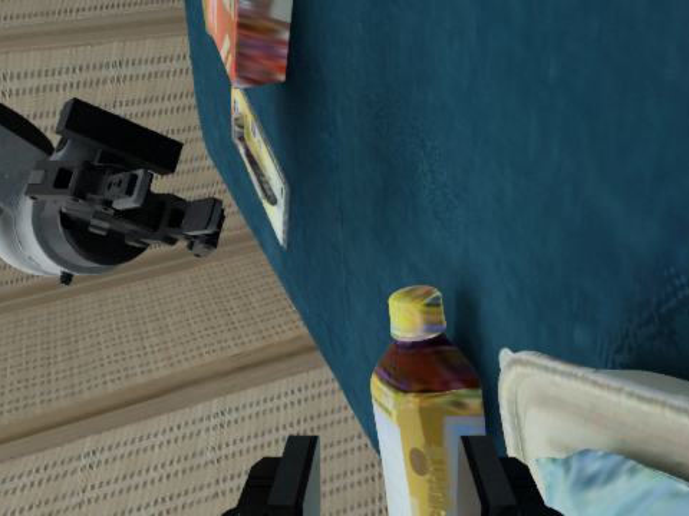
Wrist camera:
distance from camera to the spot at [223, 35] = 31in.
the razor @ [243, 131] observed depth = 39in.
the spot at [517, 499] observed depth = 7in.
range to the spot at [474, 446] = 7in.
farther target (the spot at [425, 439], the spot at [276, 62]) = The spot at [276, 62].
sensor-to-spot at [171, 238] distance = 24in.
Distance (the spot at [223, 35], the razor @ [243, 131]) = 8in.
